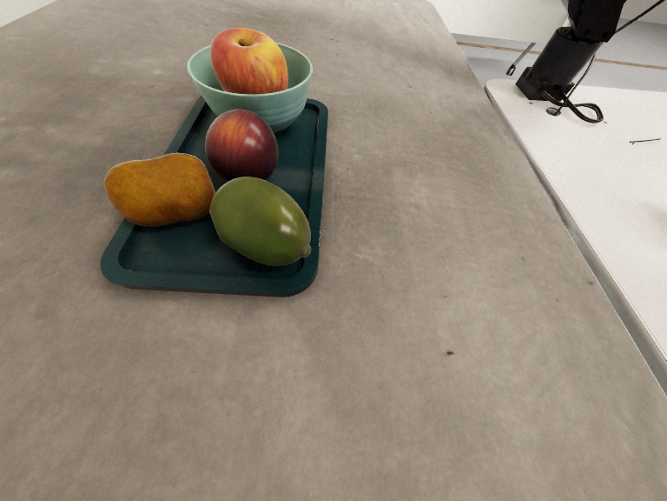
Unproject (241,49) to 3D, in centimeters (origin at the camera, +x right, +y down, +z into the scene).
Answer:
(-8.4, -18.3, 20.7)

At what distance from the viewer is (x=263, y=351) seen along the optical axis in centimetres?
15.7

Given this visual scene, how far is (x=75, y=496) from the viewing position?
0.116 meters

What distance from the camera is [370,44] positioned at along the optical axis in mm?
441

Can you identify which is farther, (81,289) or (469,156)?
(469,156)

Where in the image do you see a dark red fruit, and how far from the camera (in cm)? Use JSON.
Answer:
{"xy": [234, 132], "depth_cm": 18.1}

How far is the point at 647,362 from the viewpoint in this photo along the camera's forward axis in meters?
0.177

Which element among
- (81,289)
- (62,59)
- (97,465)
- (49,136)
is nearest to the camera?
(97,465)

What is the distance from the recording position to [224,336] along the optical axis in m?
0.160

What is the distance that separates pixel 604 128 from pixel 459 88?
21.3 centimetres

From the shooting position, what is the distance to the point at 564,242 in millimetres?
228

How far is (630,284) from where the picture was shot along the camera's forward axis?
0.203 m

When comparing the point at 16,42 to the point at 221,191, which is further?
the point at 16,42

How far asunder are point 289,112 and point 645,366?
367mm

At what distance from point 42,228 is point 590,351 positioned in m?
0.451

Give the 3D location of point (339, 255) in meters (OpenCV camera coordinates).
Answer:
(0.005, 0.004, 0.200)

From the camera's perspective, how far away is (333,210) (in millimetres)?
225

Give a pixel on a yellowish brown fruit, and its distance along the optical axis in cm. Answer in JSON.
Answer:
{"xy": [146, 201], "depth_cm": 16.2}

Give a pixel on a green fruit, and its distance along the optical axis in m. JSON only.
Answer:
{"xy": [259, 231], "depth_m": 0.146}

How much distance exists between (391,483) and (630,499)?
0.142 meters
